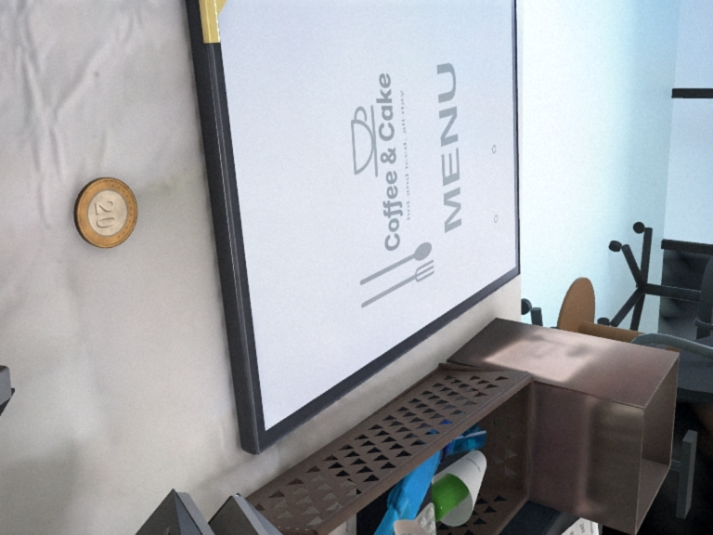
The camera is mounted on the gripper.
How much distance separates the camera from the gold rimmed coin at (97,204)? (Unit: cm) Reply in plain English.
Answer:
The camera depth at the gold rimmed coin at (97,204) is 30.6 cm.
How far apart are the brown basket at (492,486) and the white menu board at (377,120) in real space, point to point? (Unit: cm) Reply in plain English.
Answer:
Measured in 3D, the distance from the brown basket at (492,486) to the white menu board at (377,120) is 30.5 cm.
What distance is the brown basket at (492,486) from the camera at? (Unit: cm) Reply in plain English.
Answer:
The camera sees the brown basket at (492,486) at a depth of 57.9 cm.
